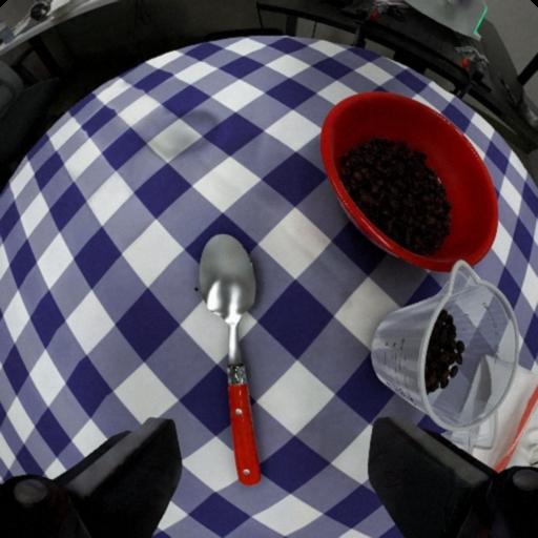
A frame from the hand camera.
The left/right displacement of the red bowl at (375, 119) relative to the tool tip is 9.5 centimetres right.
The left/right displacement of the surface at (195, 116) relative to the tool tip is 7.7 centimetres left.
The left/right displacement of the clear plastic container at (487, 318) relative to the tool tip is 14.0 centimetres right.
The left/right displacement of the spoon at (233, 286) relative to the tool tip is 2.7 centimetres left.
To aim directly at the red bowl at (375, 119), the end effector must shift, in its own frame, up.
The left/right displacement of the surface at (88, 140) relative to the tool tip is 21.1 centimetres left.
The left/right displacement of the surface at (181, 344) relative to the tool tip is 6.7 centimetres left.
